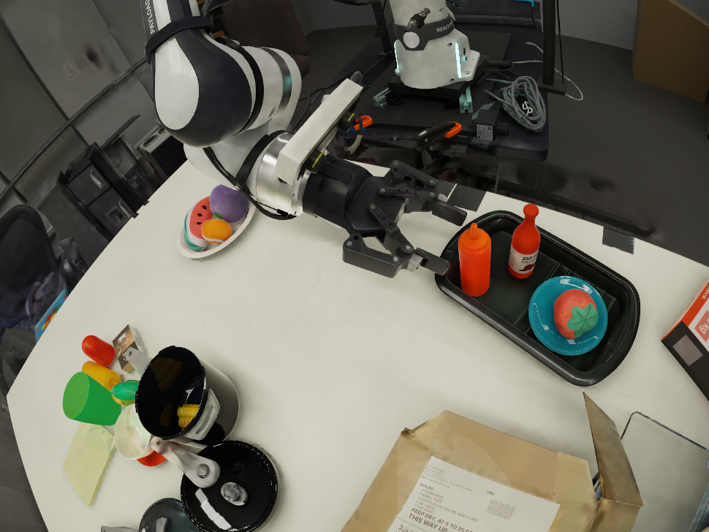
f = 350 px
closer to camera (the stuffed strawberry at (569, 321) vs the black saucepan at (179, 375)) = stuffed strawberry
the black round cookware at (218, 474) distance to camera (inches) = 12.8
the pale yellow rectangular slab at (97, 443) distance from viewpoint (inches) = 16.0
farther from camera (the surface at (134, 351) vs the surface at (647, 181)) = surface at (647, 181)
